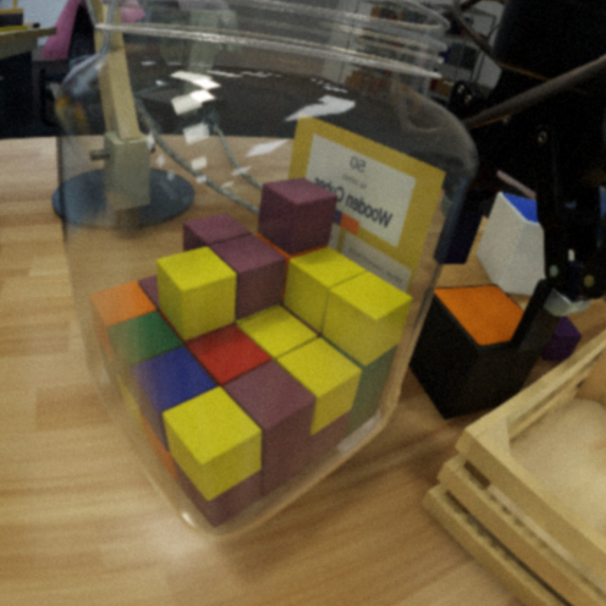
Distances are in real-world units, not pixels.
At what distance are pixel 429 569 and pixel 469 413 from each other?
9.9 centimetres

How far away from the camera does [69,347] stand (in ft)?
0.730

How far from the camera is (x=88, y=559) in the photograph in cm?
13.3

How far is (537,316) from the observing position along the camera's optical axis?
0.164 m

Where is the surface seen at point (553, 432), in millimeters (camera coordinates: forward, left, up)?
(207, -141, -81)

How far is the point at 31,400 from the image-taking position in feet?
0.614

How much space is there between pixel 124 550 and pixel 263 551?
56 millimetres

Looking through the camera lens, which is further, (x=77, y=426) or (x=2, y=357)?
(x=2, y=357)

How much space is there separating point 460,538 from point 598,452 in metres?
0.112

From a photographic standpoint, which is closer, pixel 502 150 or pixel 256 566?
pixel 256 566

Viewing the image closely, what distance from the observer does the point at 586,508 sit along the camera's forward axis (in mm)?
162

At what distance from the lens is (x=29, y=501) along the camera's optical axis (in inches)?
5.71

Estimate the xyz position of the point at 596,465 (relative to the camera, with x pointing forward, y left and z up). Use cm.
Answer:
(18.5, -15.8, -10.0)

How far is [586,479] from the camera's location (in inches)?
6.98

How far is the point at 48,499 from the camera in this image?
149 mm

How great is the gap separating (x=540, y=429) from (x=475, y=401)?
46 millimetres

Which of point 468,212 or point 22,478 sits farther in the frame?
point 468,212
